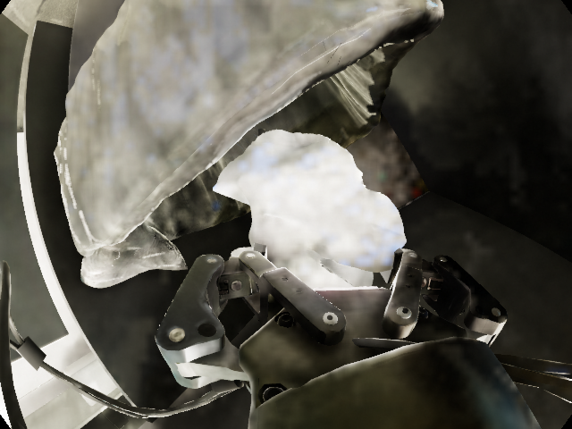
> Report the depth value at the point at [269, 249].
13.3 centimetres
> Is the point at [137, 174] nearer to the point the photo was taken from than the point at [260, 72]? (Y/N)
N
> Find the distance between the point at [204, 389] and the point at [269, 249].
24.5 centimetres
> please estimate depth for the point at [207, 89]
8.2 centimetres
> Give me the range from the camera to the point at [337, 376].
3.8 centimetres
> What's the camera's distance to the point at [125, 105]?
9.8 centimetres
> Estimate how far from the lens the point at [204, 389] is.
23.6 centimetres
